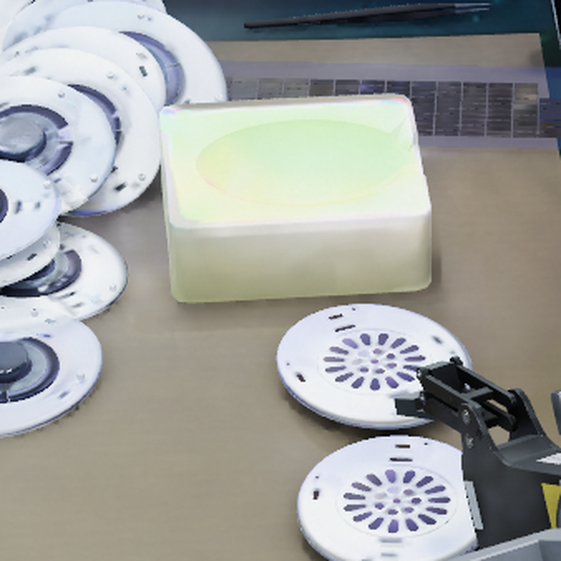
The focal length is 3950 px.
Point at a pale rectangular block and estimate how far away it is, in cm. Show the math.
Position in the image: (244, 234)
Edges: (164, 204), (428, 190)
Span in pixels = sqrt((428 - 164)^2 + (204 - 190)^2) = 264 px
Actual span ≈ 12.2 cm
Distance from the camera = focal length * actual span / span in pixels = 3950 * 12.2 / 264 = 182.5 cm
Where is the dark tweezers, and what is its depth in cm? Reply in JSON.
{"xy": [365, 15], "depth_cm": 204.4}
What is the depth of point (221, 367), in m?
1.78
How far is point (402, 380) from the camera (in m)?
1.75
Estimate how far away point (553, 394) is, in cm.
151.6
